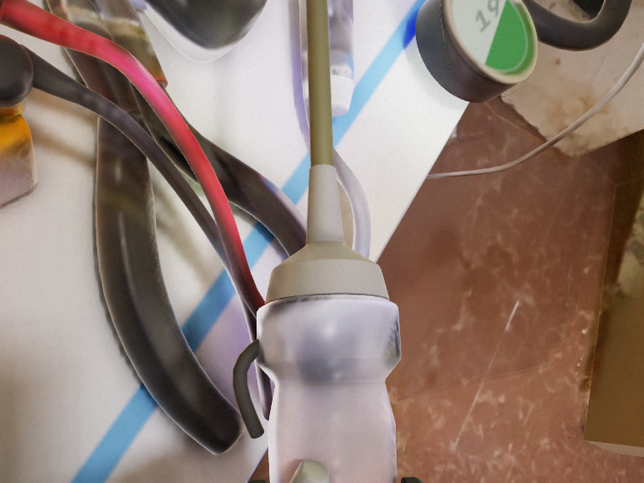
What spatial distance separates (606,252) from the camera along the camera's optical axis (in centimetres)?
147.6

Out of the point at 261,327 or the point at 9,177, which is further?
the point at 9,177

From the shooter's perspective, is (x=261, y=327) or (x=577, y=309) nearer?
(x=261, y=327)

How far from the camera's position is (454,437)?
1.159 meters

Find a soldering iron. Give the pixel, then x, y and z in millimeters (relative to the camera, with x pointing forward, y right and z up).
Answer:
(333,415), at (100, 2, -30)

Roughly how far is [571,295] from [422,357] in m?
0.466

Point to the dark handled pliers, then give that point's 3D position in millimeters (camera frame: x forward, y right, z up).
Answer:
(151, 328), at (159, -46, -24)

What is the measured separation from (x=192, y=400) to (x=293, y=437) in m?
0.069

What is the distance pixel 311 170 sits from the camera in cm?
12.1

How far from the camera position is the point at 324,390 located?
4.00 inches

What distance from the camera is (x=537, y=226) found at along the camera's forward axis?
138.2 centimetres

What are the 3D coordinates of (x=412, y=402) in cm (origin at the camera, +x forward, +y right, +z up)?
(113.3, 17.7, -31.2)

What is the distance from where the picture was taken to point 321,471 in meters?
0.095

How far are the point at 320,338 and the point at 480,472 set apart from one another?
3.944ft

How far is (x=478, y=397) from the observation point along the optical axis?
120.6 centimetres

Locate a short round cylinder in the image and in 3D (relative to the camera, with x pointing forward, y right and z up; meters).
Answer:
(480,52), at (0.225, 0.061, 0.073)

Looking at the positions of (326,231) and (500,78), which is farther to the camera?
(500,78)

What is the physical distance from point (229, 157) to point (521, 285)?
1246mm

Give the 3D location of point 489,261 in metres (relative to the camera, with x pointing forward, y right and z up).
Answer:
(1.293, 0.371, -0.044)

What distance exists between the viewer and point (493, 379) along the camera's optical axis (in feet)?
4.044
